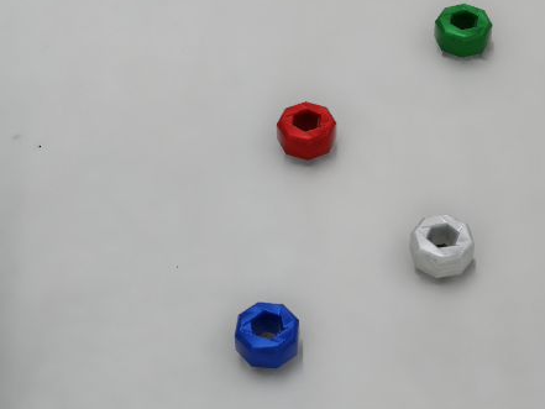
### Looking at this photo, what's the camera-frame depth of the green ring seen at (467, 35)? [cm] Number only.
54.1

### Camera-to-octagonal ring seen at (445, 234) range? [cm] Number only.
49.3

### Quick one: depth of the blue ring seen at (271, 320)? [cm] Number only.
47.2

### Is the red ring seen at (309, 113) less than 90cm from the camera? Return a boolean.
true

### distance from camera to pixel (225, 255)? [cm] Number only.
49.7

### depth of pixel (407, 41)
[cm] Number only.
55.5

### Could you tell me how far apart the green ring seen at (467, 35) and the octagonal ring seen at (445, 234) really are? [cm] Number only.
8.3

